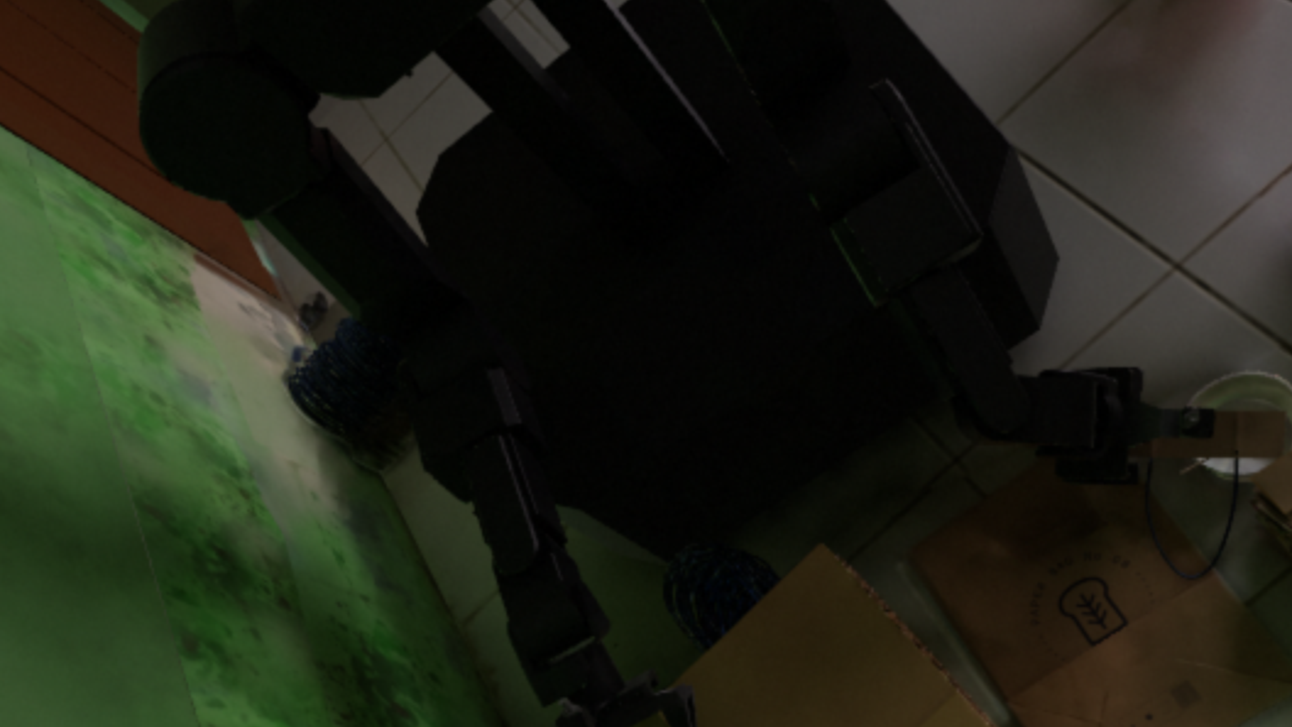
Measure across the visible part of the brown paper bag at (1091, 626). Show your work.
Physical size ≈ 20.4 cm
Edges: (998, 691), (1174, 570)
Size in the image = sqrt((1174 - 998)^2 + (691 - 570)^2) = 214 px
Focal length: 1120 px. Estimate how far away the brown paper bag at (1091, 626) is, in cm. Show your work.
Depth = focal length * physical size / size in the image = 1120 * 20.4 / 214 = 106.8 cm
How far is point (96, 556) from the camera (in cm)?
98.9
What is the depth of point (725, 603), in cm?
123.8
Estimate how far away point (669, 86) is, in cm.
110.7
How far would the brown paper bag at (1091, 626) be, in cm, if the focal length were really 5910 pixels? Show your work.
Depth = focal length * physical size / size in the image = 5910 * 20.4 / 214 = 563.4 cm
